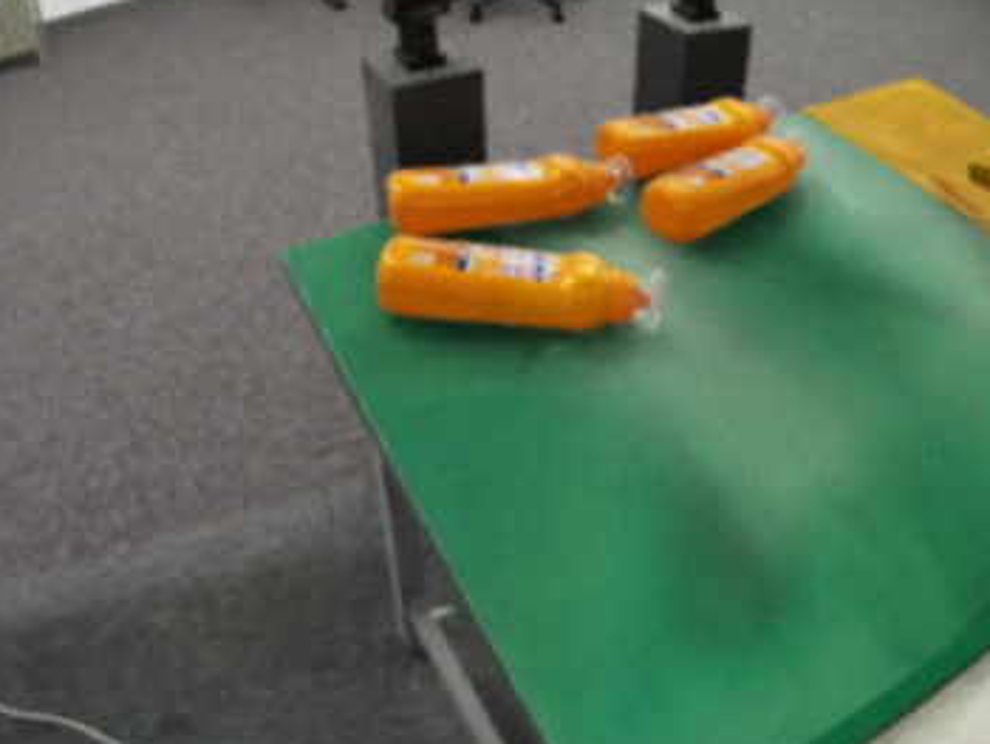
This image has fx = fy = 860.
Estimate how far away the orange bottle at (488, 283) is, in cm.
88.7
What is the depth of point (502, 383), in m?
0.842
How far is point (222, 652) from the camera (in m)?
1.454
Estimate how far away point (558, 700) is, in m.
0.586
